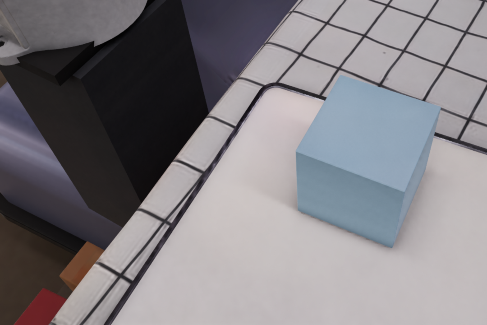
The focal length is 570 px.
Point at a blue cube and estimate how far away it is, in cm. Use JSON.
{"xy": [361, 121], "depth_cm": 35.4}
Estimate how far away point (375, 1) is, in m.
0.533
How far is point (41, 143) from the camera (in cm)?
88.5
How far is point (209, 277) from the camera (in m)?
0.373
